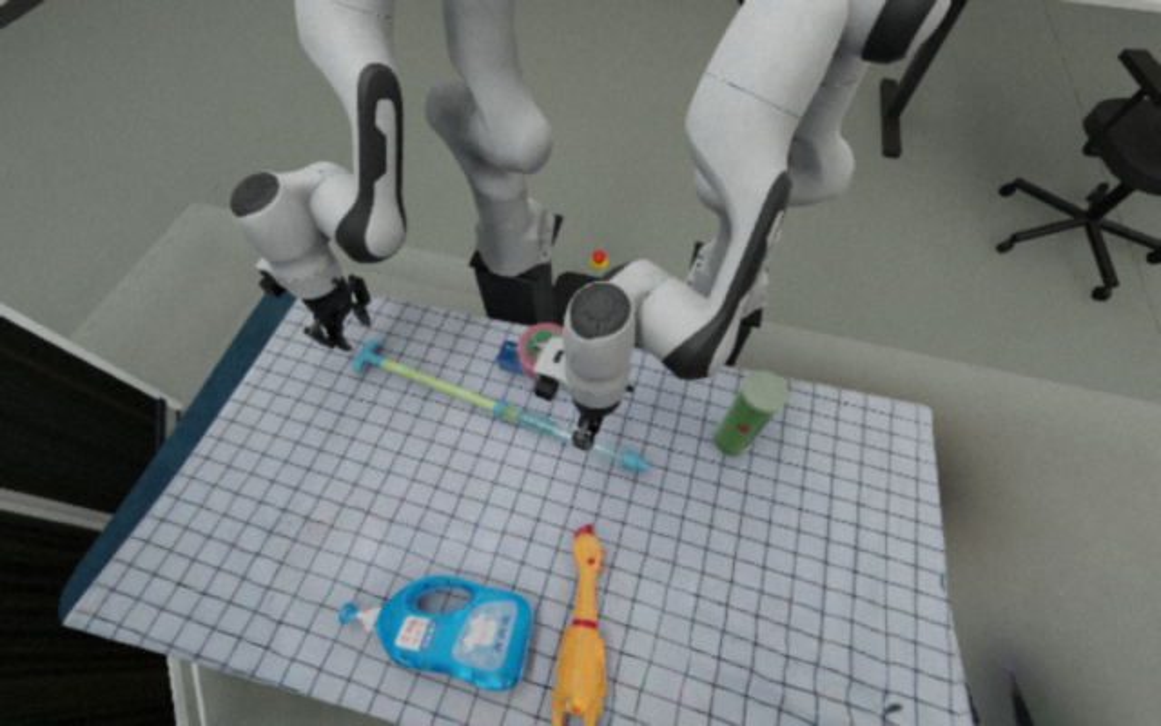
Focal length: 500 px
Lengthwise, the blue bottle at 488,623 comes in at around 9 inches.
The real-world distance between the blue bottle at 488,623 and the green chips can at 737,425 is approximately 20 inches.
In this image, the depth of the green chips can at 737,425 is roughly 33 inches.
